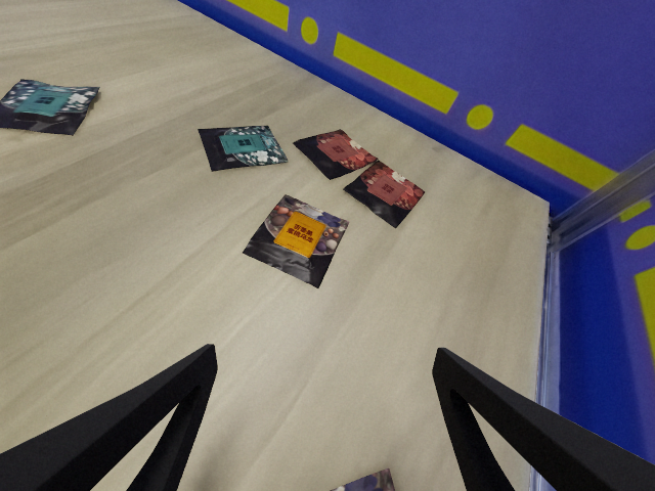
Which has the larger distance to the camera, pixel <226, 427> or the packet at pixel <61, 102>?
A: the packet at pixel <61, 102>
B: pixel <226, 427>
A
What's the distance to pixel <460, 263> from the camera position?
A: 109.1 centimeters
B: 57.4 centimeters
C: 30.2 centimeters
C
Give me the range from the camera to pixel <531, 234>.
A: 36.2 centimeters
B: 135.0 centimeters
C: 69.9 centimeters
A
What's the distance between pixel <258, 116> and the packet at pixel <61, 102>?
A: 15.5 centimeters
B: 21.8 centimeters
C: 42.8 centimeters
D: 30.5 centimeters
B
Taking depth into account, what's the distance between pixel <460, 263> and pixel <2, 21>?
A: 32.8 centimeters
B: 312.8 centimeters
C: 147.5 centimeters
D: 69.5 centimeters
D
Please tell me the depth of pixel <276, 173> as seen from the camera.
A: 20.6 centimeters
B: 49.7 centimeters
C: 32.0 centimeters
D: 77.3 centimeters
C
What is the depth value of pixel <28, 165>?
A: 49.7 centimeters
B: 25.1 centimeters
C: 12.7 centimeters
B
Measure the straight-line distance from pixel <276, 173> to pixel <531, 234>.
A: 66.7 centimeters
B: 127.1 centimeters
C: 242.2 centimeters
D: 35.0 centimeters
D
